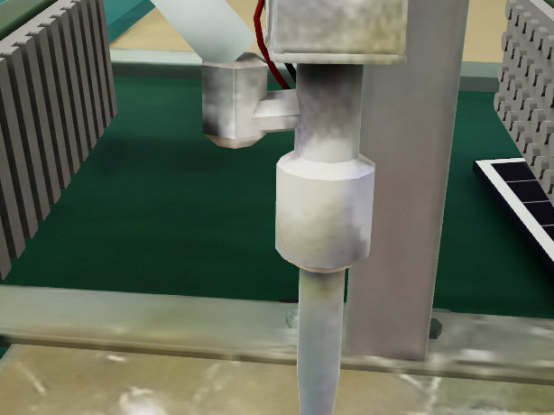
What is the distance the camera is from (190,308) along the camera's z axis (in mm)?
351

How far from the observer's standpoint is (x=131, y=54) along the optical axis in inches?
27.56

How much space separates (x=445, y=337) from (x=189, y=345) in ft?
0.39

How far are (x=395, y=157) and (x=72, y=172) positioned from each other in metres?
0.19

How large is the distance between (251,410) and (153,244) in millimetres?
158

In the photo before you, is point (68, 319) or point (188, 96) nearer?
point (68, 319)

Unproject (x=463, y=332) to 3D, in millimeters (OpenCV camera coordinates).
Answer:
(87, 58, 329)

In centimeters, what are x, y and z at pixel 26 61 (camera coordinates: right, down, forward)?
(-2.9, -1.7, 8.4)

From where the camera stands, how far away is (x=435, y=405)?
0.30 metres

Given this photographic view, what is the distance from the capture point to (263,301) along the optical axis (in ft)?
1.16

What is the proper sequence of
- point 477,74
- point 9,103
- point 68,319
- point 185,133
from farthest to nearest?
point 477,74
point 185,133
point 68,319
point 9,103

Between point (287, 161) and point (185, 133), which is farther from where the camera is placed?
point (185, 133)

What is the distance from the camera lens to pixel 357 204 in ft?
0.59

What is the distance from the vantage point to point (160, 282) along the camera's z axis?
1.302 ft

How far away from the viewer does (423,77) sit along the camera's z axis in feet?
0.83

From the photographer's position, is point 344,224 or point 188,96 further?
point 188,96

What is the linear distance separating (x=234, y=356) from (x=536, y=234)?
0.631ft

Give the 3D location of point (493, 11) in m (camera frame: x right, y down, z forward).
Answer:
(0.268, -0.243, 0.850)

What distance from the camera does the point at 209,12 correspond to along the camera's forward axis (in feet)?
0.56

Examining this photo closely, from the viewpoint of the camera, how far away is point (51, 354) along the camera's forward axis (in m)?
0.33

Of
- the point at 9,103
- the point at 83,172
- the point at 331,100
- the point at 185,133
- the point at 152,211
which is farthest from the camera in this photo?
the point at 185,133

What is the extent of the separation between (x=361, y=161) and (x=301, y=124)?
0.061 feet

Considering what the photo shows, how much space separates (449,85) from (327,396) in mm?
120
